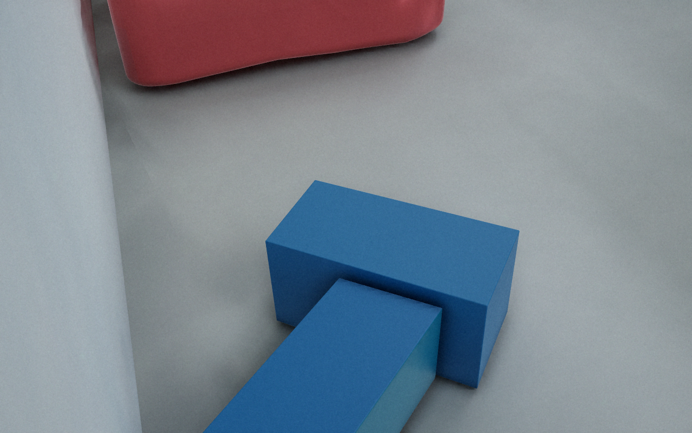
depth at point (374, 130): 38.1 cm
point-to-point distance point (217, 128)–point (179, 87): 5.9 cm
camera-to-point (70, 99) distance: 26.9 cm
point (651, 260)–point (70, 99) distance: 23.7 cm
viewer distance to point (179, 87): 43.3 cm
